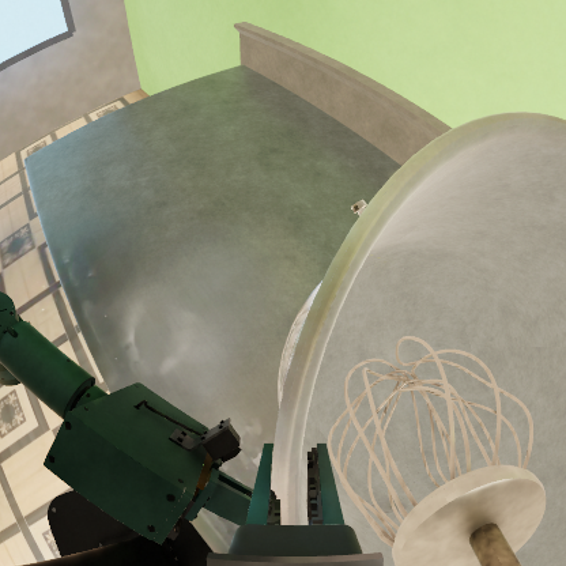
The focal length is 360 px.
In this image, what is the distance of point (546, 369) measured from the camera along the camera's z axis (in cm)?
33.5

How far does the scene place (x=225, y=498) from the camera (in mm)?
230

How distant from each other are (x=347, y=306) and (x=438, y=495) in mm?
276

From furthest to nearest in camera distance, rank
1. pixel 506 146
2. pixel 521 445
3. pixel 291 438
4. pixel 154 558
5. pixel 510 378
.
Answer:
pixel 154 558 → pixel 510 378 → pixel 521 445 → pixel 506 146 → pixel 291 438

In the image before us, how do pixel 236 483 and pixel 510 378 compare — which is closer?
pixel 236 483

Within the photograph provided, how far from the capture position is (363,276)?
0.42 metres

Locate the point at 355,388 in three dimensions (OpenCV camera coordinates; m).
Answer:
(0.097, 0.141, 0.461)

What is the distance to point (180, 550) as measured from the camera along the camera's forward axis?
0.64 metres

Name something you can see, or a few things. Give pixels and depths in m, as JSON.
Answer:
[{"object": "wire whisk", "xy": [442, 547], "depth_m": 0.183}]

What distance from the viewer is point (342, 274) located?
0.12 meters

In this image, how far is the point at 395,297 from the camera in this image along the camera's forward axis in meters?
0.45

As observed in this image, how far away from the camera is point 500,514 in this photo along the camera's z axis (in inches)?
7.03

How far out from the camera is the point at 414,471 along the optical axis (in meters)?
0.40

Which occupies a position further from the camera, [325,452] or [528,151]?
[528,151]

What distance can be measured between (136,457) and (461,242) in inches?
14.03

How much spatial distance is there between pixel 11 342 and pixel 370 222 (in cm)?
27.0

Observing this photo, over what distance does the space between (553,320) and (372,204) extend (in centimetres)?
33.7

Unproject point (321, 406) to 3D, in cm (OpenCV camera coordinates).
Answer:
(4.8, 15.3, 42.8)
